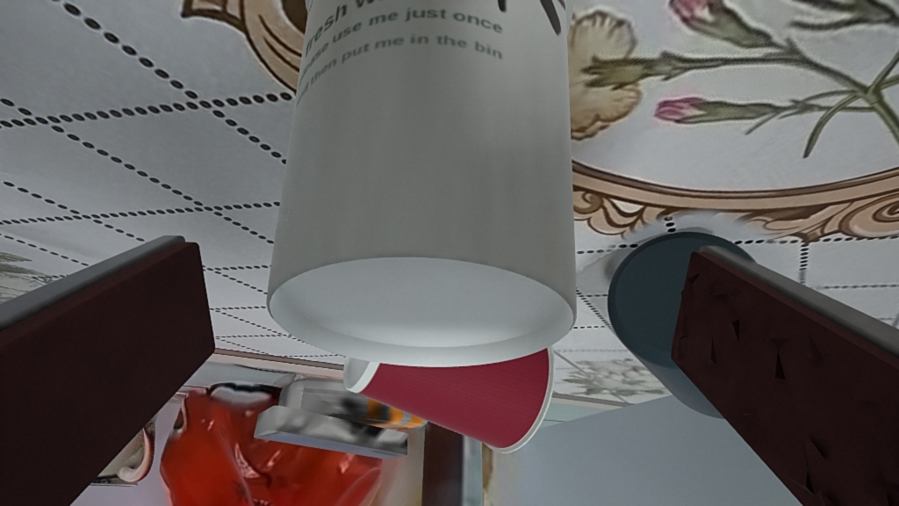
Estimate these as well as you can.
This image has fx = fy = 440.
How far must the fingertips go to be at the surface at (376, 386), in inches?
Approx. 6.9 inches

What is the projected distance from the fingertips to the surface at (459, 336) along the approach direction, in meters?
Approx. 0.012 meters

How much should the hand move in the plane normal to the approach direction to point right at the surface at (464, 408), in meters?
0.011 meters right, then 0.128 meters down

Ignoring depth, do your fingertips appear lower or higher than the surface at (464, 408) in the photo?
Higher

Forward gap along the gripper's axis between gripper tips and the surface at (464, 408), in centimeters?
Approx. 13.6 centimeters

